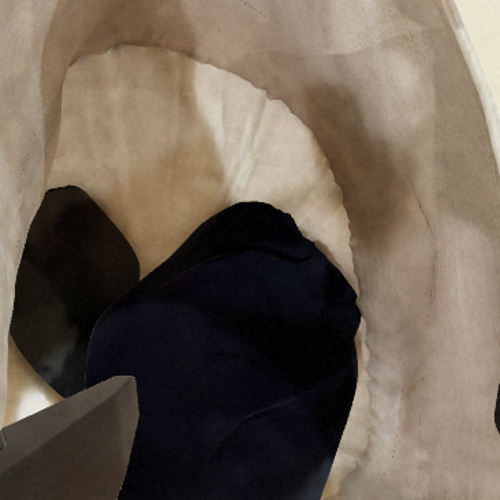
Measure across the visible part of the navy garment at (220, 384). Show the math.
Physical span ≈ 23.0 cm
Endpoints: (90, 340), (345, 427)
Span in pixels = √((345 − 90)² + (427 − 340)²) = 269 px
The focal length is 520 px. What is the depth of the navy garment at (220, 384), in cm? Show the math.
Depth = focal length × physical span / span in pixels = 520 × 23.0 / 269 = 44.5 cm
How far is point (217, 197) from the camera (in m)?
0.543
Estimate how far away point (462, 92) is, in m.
0.235
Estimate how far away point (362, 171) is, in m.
0.400
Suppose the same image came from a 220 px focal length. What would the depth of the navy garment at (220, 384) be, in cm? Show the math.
Depth = focal length × physical span / span in pixels = 220 × 23.0 / 269 = 18.8 cm
